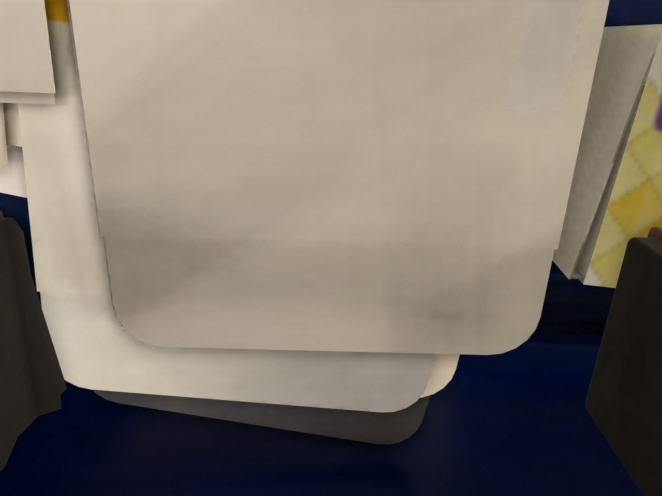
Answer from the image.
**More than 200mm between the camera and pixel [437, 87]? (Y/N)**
N

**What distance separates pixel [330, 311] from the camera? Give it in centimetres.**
about 8.1cm

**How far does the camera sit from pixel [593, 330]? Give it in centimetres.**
about 15.9cm

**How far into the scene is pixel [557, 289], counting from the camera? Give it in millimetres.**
about 164mm

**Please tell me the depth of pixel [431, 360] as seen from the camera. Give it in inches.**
about 3.6in

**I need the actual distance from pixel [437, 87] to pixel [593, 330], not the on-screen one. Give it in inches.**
about 4.7in

